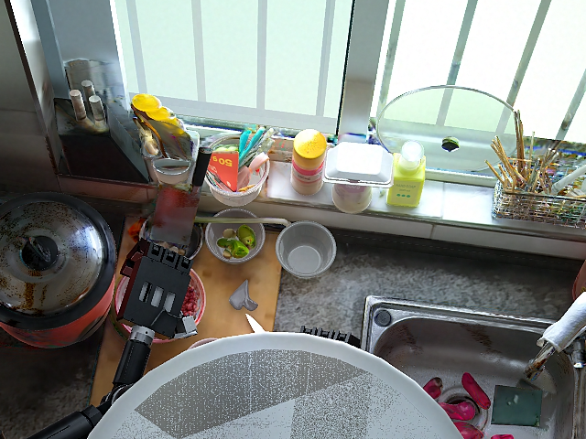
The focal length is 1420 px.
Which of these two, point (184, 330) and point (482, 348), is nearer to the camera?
point (184, 330)

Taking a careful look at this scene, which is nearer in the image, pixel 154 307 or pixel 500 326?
pixel 154 307

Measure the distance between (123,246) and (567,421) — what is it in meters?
0.98

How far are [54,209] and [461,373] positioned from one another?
0.94 meters

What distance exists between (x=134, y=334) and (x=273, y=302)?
13.96 inches

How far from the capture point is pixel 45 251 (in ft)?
8.80

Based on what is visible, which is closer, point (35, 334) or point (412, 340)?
point (35, 334)

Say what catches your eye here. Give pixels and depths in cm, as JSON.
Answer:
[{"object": "grey plastic tub", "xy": [313, 252], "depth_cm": 298.3}, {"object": "cleaver", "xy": [171, 218], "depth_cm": 290.4}, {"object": "white cloth", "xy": [558, 338], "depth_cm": 252.6}, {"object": "pink utensil", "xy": [253, 167], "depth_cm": 282.5}]

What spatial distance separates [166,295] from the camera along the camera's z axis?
272.1cm

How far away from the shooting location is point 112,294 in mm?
2825

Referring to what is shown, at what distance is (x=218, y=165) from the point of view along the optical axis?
9.230 ft

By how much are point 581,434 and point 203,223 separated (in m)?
0.88

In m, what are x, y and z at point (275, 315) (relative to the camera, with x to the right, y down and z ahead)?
(-0.037, 0.196, 2.908)

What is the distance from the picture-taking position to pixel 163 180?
283.0 centimetres

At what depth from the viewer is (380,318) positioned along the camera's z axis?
115.24 inches

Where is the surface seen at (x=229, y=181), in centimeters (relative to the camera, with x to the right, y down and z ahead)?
(-12.7, -7.6, 283.0)

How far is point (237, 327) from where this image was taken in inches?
113.93

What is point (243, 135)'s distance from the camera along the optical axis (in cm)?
282.8
